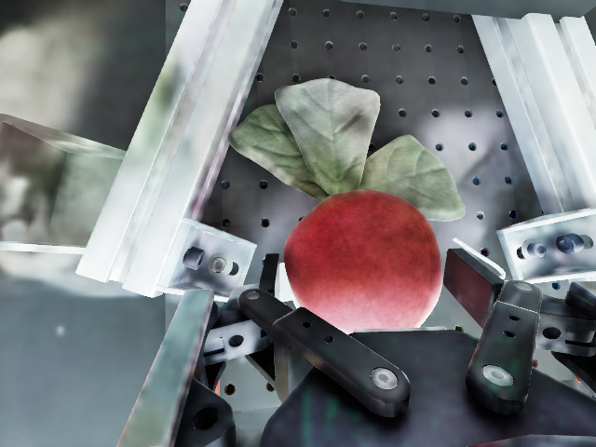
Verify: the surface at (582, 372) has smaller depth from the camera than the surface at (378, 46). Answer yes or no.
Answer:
Yes
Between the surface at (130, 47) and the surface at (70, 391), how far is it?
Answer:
Approx. 231mm
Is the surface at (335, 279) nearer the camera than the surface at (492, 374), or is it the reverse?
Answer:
The surface at (492, 374)
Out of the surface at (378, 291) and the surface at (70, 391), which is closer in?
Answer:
The surface at (378, 291)
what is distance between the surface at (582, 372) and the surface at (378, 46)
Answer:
Approx. 219mm
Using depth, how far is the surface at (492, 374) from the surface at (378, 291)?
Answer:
Approx. 56mm
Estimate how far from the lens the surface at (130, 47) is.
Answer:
Approx. 215mm
